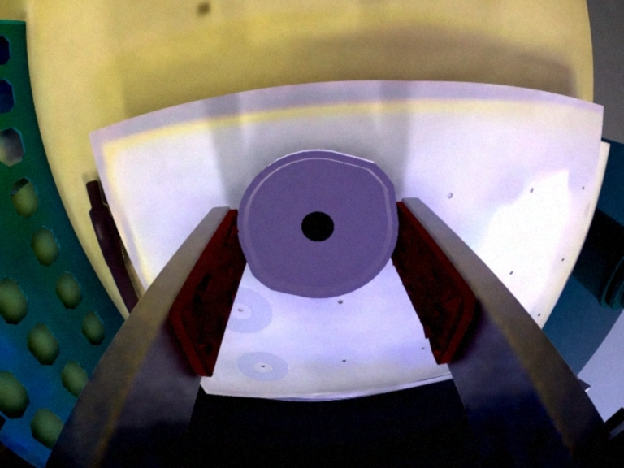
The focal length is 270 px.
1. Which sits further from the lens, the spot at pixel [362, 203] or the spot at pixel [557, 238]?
the spot at pixel [557, 238]
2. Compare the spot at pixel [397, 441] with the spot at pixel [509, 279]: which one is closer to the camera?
the spot at pixel [509, 279]
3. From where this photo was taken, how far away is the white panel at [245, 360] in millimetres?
123 mm
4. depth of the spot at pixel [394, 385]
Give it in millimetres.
142 mm
